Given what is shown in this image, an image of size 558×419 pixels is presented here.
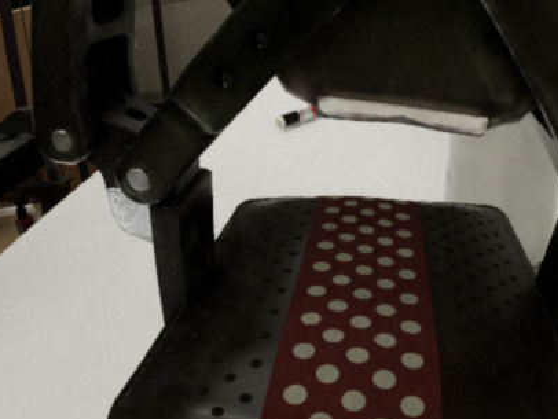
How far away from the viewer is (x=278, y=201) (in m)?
0.156

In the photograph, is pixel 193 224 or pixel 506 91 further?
pixel 193 224

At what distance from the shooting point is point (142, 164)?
0.093 meters

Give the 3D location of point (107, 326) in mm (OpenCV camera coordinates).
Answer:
(-106, 73, 289)

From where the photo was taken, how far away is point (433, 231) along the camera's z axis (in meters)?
0.131

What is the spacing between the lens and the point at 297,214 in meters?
0.142

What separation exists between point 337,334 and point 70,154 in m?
0.065

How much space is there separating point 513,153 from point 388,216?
162 mm

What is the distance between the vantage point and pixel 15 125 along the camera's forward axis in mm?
542

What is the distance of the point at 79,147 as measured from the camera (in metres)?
0.095

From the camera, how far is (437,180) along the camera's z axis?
0.416m

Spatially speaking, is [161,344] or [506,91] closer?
[506,91]

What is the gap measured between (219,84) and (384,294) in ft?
0.186

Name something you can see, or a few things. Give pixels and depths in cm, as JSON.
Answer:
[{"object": "dark wallet", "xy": [415, 335], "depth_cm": 9.1}]

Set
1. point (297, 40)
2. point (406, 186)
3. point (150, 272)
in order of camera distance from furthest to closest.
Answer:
point (406, 186) → point (150, 272) → point (297, 40)

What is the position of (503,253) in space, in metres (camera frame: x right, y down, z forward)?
(0.060, 0.012, 0.122)

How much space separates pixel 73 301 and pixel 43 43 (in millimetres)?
264

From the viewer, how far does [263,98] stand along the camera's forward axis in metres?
0.702
